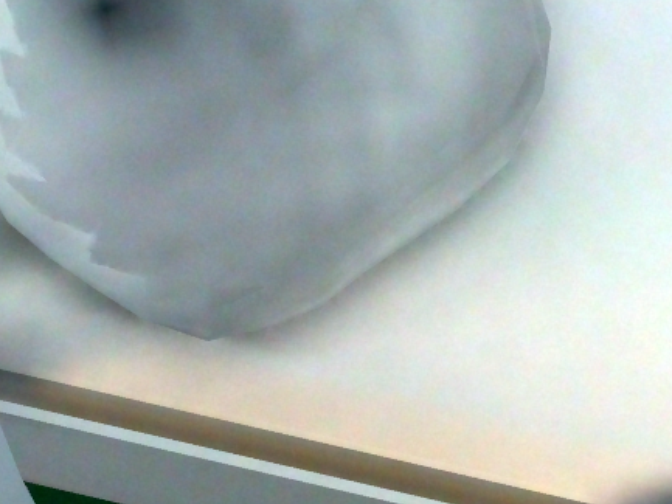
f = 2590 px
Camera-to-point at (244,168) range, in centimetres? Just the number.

32.1

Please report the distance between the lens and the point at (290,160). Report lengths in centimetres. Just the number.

32.1

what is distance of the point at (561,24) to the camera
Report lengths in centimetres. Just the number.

36.4

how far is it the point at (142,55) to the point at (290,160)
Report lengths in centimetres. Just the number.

2.3

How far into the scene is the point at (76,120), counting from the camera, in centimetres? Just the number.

32.0

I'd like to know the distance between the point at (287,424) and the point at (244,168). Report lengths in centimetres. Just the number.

4.1

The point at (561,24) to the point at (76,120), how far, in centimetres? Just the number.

7.9

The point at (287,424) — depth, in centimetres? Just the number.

34.4

